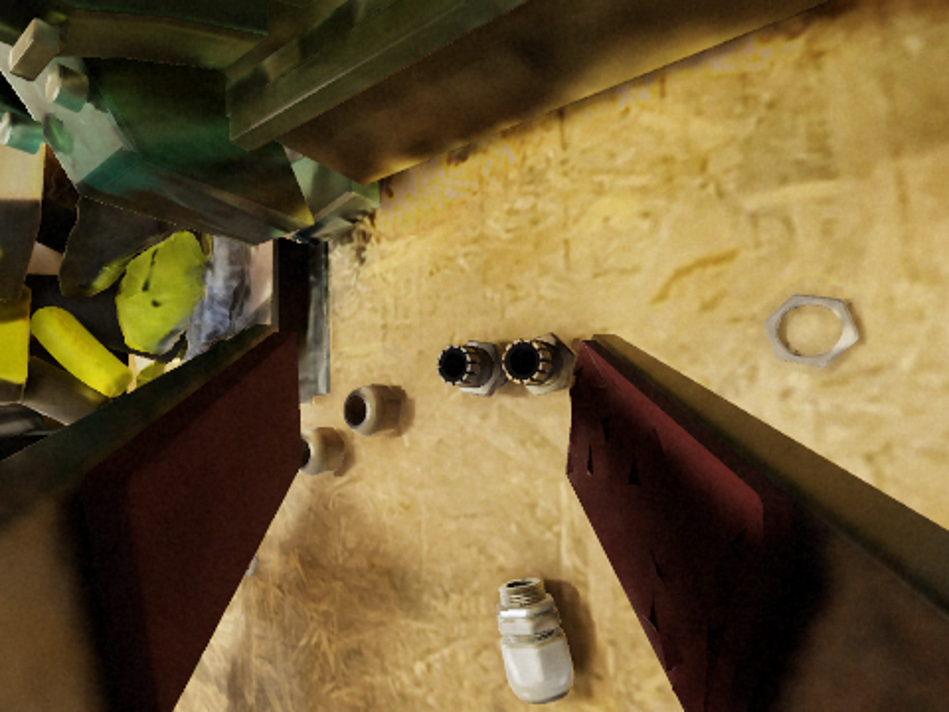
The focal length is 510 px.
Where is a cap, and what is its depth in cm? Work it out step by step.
Pixel: (376, 400)
Edges: (344, 410), (401, 410)
Span in pixels = 401 − 344 = 57 px
Real span ≈ 3.4 cm
Depth = focal length × real span / span in pixels = 510 × 3.4 / 57 = 30.4 cm
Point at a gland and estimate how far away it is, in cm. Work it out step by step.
Pixel: (524, 645)
Edges: (502, 647), (565, 635)
Span in pixels = √((565 − 502)² + (647 − 635)²) = 64 px
Real span ≈ 2.8 cm
Depth = focal length × real span / span in pixels = 510 × 2.8 / 64 = 22.3 cm
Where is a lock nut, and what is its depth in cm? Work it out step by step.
Pixel: (819, 301)
Edges: (810, 295), (810, 365)
Span in pixels = 365 − 295 = 70 px
Real span ≈ 2.6 cm
Depth = focal length × real span / span in pixels = 510 × 2.6 / 70 = 18.9 cm
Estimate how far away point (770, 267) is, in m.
0.202
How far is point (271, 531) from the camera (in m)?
0.367
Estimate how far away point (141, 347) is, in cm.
38.6
